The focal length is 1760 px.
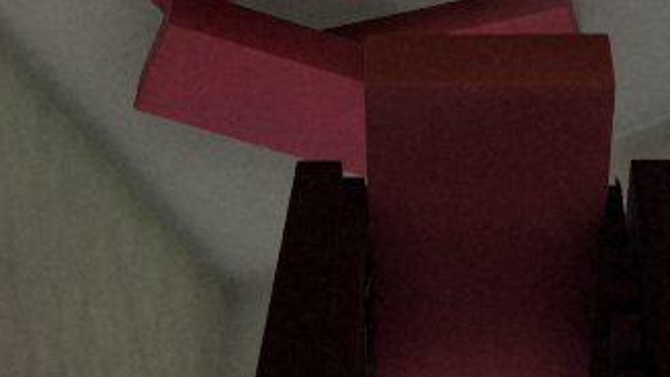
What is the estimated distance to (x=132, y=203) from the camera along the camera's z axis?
0.29m

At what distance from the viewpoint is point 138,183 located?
0.29 metres

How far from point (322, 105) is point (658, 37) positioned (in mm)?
52

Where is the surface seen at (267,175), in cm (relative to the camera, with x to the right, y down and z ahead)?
(-1.1, -0.2, 28.4)

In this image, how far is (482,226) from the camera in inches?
5.86

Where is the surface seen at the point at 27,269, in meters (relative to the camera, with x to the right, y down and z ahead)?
(-0.044, 0.011, 0.254)

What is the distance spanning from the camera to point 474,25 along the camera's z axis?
0.826ft

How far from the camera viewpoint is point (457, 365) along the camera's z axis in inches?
6.28

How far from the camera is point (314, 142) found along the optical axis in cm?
25.7

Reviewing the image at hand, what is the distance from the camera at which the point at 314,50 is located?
0.808 feet

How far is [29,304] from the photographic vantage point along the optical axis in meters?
0.25

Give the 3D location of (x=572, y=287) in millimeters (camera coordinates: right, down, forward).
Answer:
(21, 9, 153)

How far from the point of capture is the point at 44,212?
0.861 ft
